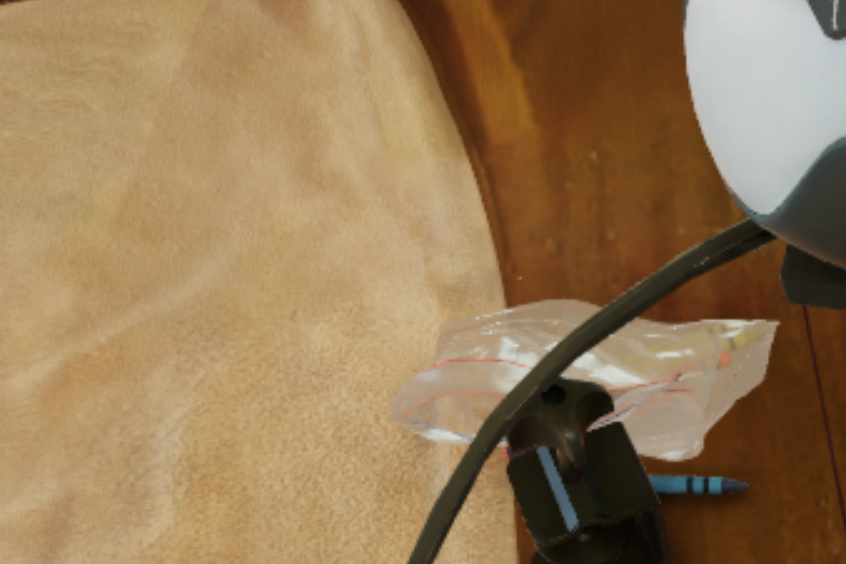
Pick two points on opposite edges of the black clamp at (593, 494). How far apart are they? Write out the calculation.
Real size ≈ 5.4 cm
Endpoints: (524, 521), (648, 474)
Size in pixels = sqrt((648 - 524)^2 + (521 - 474)^2) = 133 px
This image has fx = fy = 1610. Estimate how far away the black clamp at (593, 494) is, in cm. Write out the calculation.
Depth = focal length * real size / size in pixels = 1610 * 5.4 / 133 = 65.4 cm
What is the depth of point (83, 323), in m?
0.89
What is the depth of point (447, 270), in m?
0.83
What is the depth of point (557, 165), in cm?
90.0
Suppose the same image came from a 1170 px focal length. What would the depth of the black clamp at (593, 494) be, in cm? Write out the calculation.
Depth = focal length * real size / size in pixels = 1170 * 5.4 / 133 = 47.5 cm
